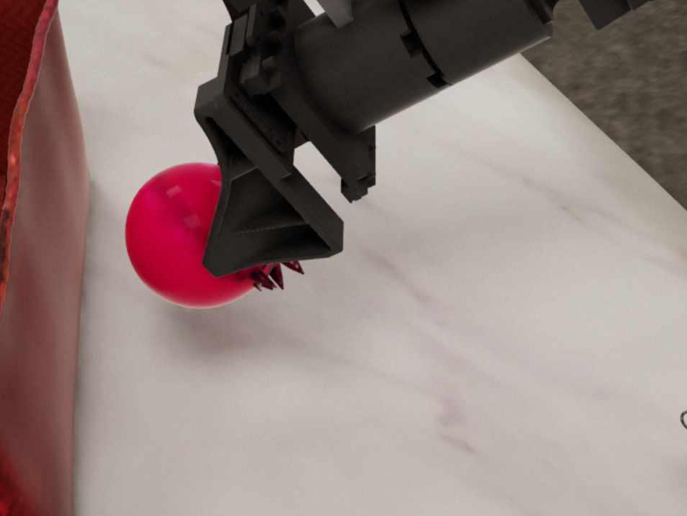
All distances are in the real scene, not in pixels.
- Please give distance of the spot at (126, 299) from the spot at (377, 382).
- My estimate is 0.176m.
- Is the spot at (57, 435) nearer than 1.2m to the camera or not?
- yes
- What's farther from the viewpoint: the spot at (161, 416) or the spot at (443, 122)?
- The spot at (443, 122) is deeper.
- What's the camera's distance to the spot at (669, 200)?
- 0.799m or so.
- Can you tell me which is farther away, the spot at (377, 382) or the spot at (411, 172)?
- The spot at (411, 172) is the more distant one.
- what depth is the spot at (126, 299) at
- The spot at (126, 299) sits about 0.720m away.
